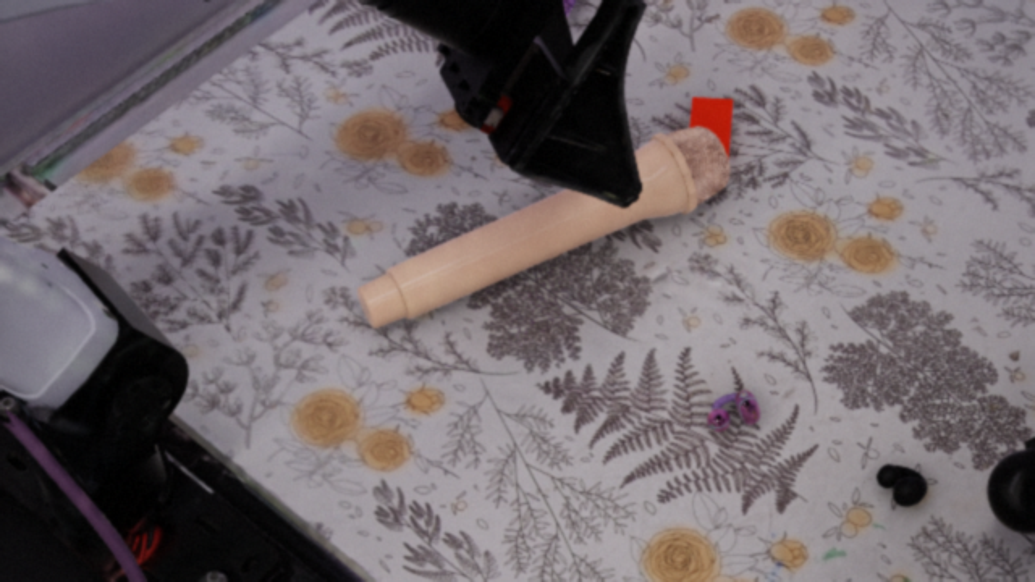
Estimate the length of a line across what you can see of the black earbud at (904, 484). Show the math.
Physical span ≈ 2.7 cm
Opposite edges: (884, 464), (920, 500)
Span in pixels = √((920 - 884)² + (500 - 464)²) = 51 px
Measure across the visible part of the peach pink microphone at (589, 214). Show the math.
Physical span ≈ 23.3 cm
Opposite edges: (372, 324), (724, 147)
Span in pixels = √((724 - 372)² + (324 - 147)²) = 394 px
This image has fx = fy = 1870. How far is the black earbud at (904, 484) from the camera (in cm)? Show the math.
Distance from the camera = focal length · physical span / span in pixels = 1870 · 2.7 / 51 = 99.0 cm
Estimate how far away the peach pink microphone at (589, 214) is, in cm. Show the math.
Distance from the camera = focal length · physical span / span in pixels = 1870 · 23.3 / 394 = 110.6 cm
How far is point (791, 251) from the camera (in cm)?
111.4
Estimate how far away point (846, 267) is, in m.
1.104
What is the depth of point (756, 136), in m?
1.175
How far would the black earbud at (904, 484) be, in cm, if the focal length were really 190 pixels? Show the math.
Distance from the camera = focal length · physical span / span in pixels = 190 · 2.7 / 51 = 10.1 cm
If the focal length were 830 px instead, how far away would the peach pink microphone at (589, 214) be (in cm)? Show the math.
Distance from the camera = focal length · physical span / span in pixels = 830 · 23.3 / 394 = 49.1 cm
